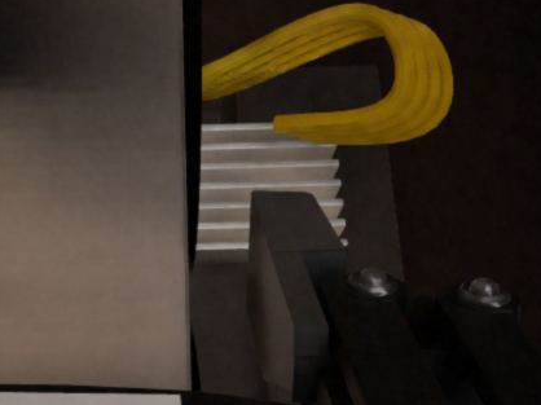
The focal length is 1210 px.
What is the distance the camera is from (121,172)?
0.125 meters

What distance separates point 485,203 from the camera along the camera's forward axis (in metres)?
0.257

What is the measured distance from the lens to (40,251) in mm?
121

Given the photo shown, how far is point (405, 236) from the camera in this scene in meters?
0.253

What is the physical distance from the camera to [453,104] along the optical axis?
10.39 inches

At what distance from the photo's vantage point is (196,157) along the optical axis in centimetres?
15.4

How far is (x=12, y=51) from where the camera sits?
0.421 ft

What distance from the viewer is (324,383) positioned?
107 millimetres
